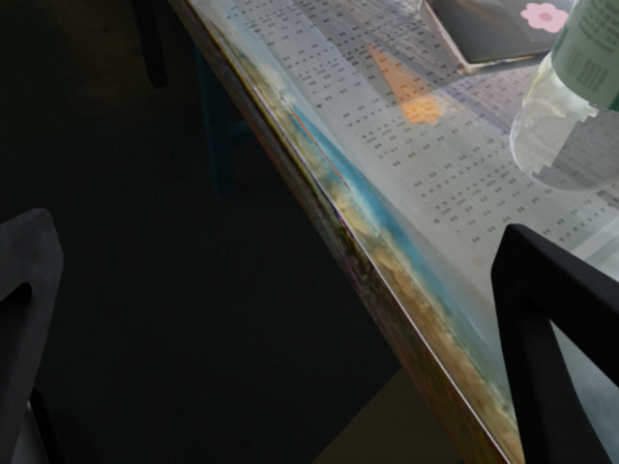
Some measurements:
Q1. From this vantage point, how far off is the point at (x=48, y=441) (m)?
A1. 0.78

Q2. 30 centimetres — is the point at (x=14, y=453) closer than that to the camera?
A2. nope

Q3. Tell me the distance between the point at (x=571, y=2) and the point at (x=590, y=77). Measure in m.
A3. 0.17

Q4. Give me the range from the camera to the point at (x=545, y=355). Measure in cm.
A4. 10

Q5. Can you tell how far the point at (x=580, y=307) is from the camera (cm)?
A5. 9

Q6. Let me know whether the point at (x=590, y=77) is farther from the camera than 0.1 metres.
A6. yep

